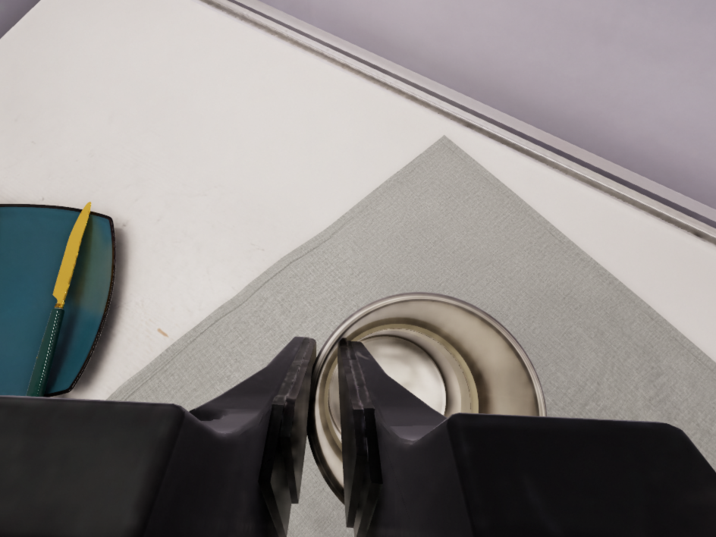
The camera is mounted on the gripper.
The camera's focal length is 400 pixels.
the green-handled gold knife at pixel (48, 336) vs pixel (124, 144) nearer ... green-handled gold knife at pixel (48, 336)
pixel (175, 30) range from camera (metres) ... 0.478
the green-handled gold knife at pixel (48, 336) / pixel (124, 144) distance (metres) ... 0.222
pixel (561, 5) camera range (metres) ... 0.370
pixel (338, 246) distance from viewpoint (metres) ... 0.402
